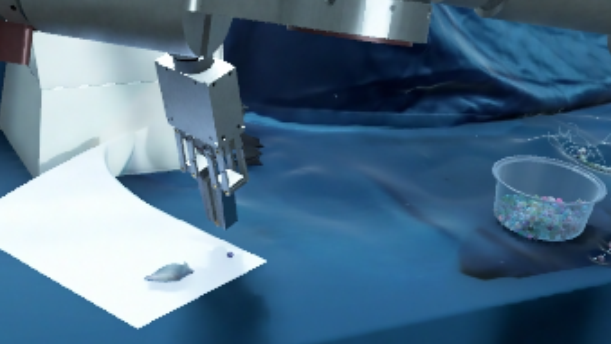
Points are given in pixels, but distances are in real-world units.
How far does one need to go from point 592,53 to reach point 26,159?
3.349ft

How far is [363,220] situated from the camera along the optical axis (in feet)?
4.20

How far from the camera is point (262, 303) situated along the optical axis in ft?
3.49

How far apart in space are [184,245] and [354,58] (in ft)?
1.57

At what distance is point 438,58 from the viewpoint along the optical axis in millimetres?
1551

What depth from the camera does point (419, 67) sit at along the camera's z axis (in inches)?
60.87

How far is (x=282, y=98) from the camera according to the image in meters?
1.53

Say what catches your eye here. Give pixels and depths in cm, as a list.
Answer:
- clear bowl (528, 170): 136.4 cm

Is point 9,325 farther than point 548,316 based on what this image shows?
No

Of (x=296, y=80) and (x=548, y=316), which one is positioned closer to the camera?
(x=548, y=316)

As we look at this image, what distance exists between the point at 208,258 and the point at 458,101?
637 mm

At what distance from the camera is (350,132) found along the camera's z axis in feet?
5.04

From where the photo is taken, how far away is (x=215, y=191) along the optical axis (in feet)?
3.65

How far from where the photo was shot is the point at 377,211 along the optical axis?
4.274ft

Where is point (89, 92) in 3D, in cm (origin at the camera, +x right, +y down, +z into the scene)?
(-27.0, -9.9, 123.2)

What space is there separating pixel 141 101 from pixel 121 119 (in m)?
0.03

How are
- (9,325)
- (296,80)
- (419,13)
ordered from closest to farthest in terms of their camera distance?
(419,13) → (9,325) → (296,80)

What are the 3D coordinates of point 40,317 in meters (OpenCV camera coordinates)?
(-0.268, 0.147, 0.984)
